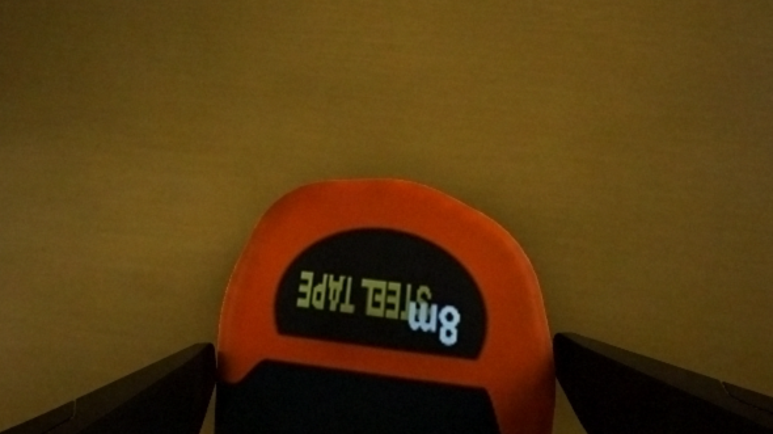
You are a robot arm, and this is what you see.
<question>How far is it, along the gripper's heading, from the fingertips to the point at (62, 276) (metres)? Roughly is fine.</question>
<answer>0.04 m.</answer>
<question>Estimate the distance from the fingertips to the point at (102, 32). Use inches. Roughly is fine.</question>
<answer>7 in.</answer>
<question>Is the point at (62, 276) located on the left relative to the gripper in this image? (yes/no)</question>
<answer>Yes.</answer>
